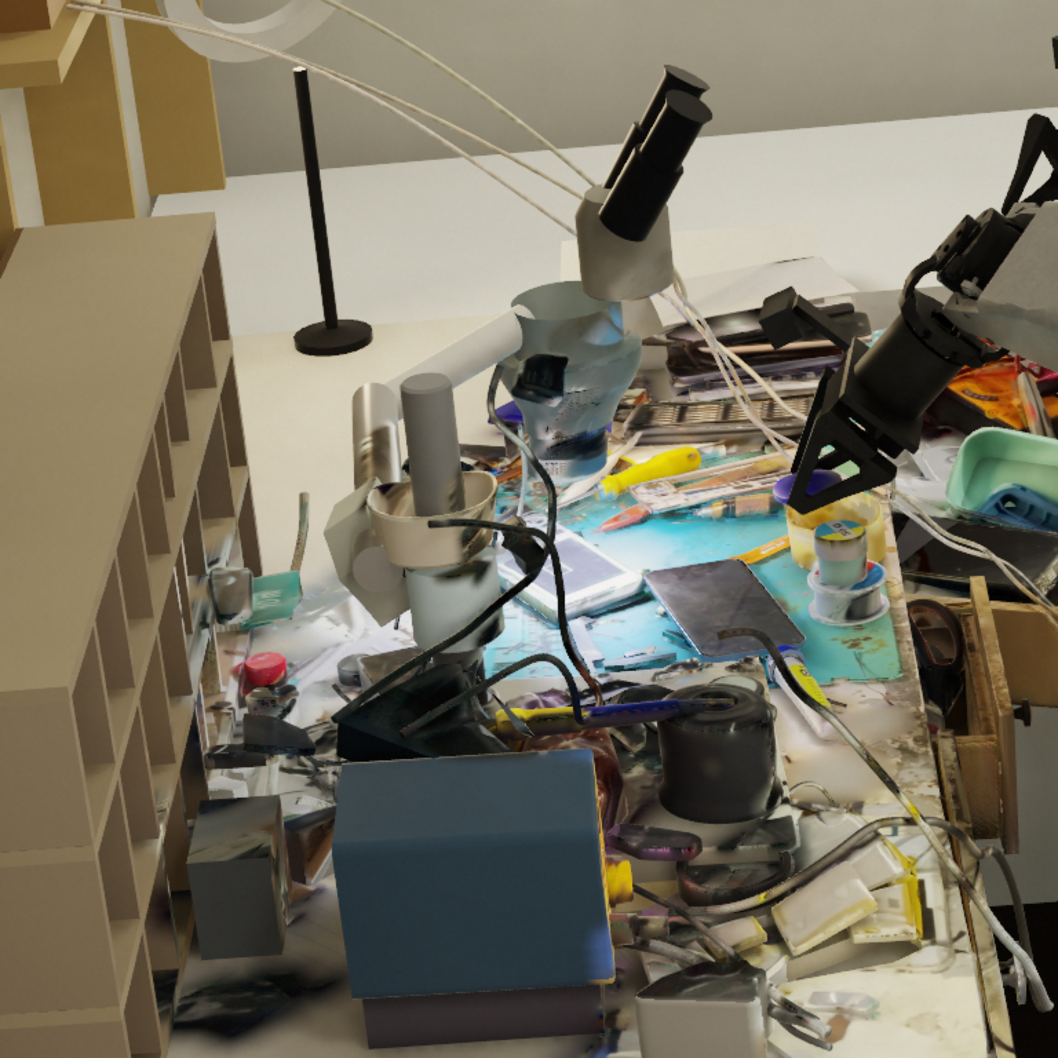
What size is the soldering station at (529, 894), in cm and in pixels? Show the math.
True size ≈ 17.9 cm
Opposite edges: (339, 907), (632, 887)
Apparent size = √((632 - 339)² + (907 - 887)²) = 294 px
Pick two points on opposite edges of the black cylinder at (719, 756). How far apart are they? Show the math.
True size ≈ 9.1 cm
Opposite edges: (718, 683), (721, 823)
Apparent size = √((721 - 718)² + (823 - 683)²) = 140 px
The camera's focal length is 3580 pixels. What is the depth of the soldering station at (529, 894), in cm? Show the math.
Distance = focal length × true size / apparent size = 3580 × 17.9 / 294 = 218.0 cm
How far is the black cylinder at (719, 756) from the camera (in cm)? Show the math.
Distance = focal length × true size / apparent size = 3580 × 9.1 / 140 = 232.7 cm
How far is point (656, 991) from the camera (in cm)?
202.1
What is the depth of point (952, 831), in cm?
224.0
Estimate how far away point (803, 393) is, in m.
2.923
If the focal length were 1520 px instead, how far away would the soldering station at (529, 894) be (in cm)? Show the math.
Distance = focal length × true size / apparent size = 1520 × 17.9 / 294 = 92.5 cm
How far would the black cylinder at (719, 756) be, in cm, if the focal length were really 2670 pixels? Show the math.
Distance = focal length × true size / apparent size = 2670 × 9.1 / 140 = 173.6 cm
